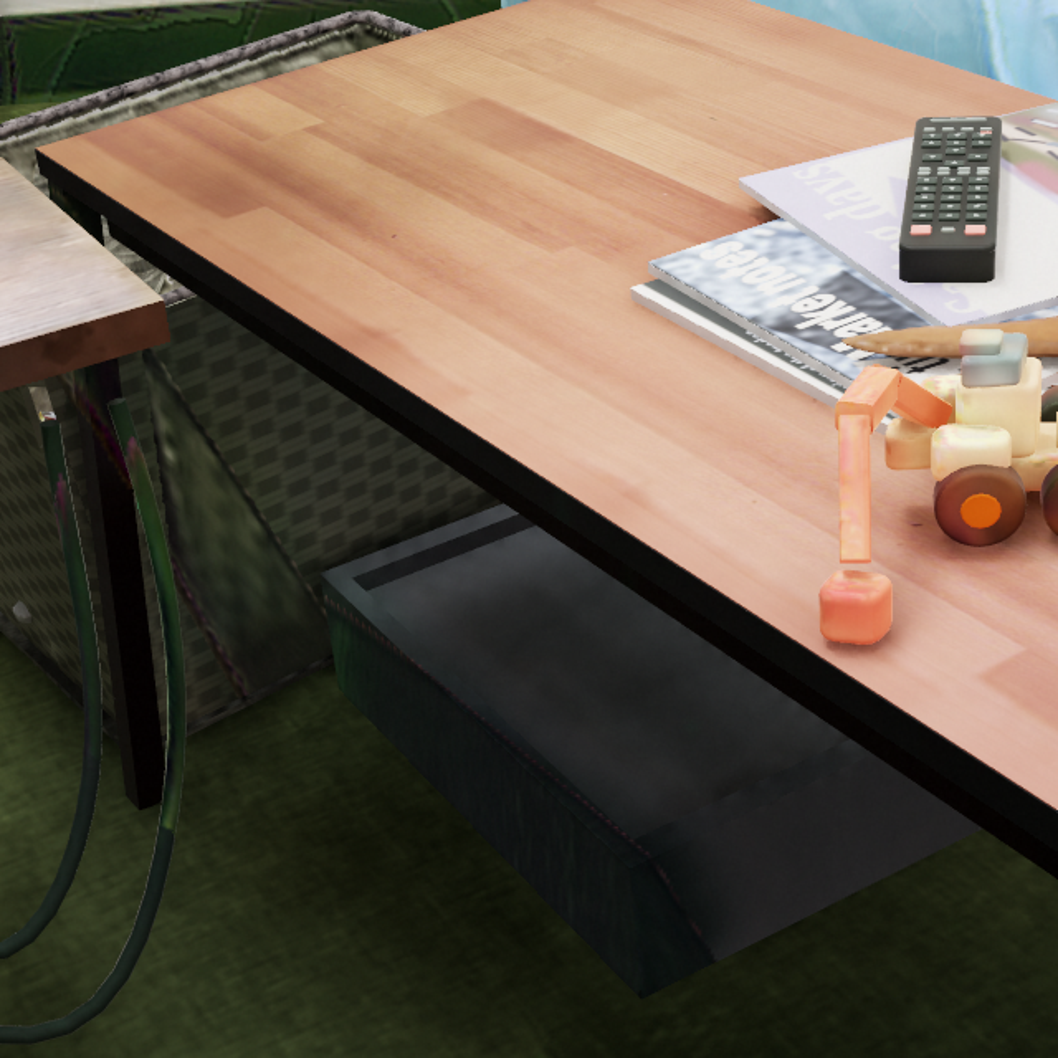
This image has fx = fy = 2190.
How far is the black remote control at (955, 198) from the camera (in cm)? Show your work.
True span ≈ 4.3 cm
Opposite edges: (904, 196), (998, 201)
Span in pixels = √((998 − 904)² + (201 − 196)²) = 94 px
Depth = focal length × true span ÷ span in pixels = 2190 × 4.3 ÷ 94 = 100.2 cm
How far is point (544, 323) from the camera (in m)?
1.021
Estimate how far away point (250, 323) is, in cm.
115.6
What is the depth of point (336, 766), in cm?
151.3
